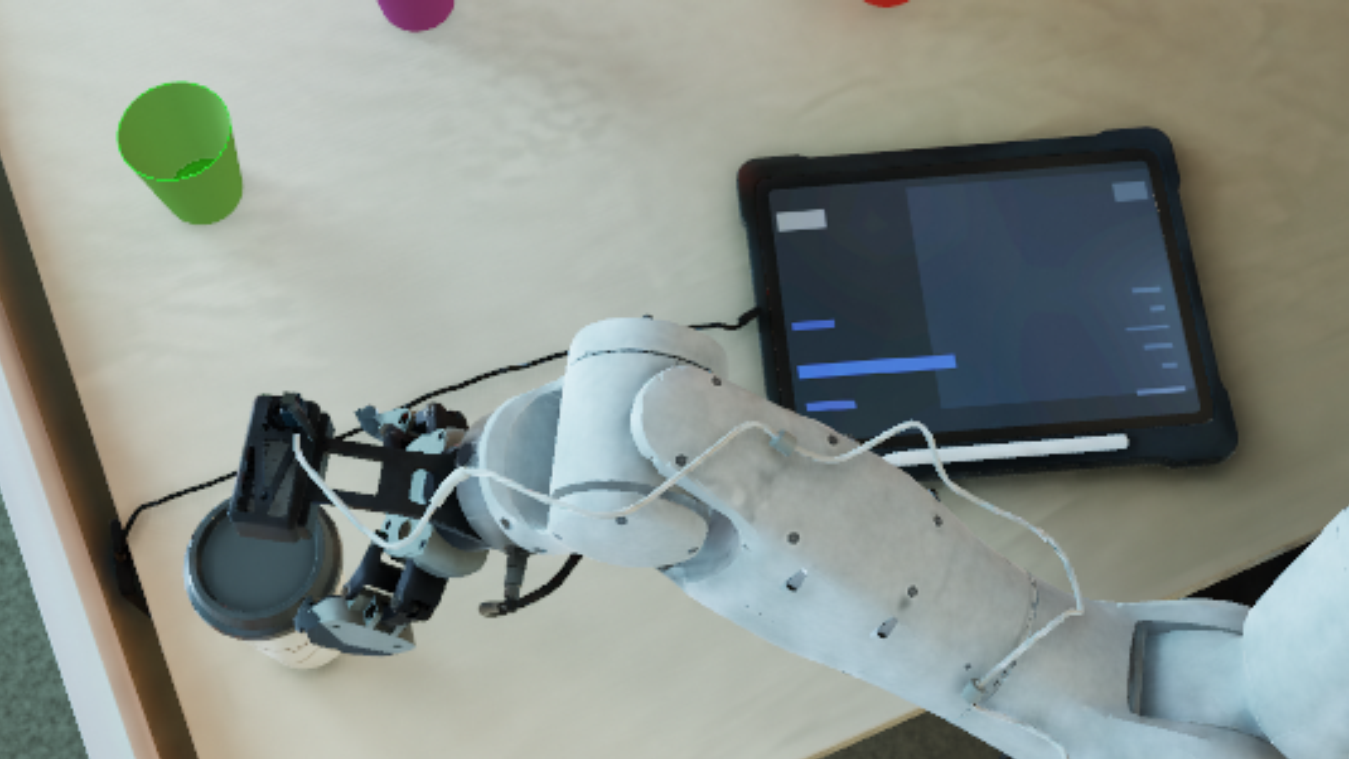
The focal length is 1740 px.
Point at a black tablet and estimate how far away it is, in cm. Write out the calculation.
Pixel: (999, 336)
Edges: (756, 329), (1202, 294)
Size in pixels = √((1202 - 756)² + (329 - 294)²) = 447 px
Physical size ≈ 30.6 cm
Depth = focal length × physical size / size in pixels = 1740 × 30.6 / 447 = 119.1 cm
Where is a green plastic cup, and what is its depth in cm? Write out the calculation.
Pixel: (205, 180)
Edges: (140, 95), (239, 201)
Size in pixels = √((239 - 140)² + (201 - 95)²) = 145 px
Physical size ≈ 10.0 cm
Depth = focal length × physical size / size in pixels = 1740 × 10.0 / 145 = 120.0 cm
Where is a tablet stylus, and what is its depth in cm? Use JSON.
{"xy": [989, 450], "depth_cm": 115.0}
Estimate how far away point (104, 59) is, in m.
1.317
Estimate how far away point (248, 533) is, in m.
0.850
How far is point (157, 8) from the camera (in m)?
1.332
